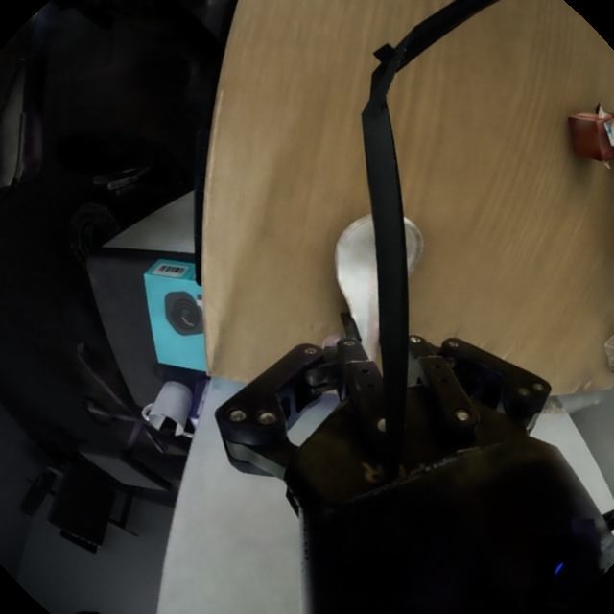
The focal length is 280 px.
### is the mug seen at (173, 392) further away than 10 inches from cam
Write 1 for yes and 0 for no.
1

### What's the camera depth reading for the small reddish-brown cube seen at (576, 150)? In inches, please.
roughly 4.0 inches

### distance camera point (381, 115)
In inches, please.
roughly 1.9 inches

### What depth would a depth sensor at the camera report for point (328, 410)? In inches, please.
roughly 12.3 inches

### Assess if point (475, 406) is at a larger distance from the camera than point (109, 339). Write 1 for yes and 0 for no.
0

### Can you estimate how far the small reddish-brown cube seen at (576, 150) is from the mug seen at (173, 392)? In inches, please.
roughly 24.5 inches

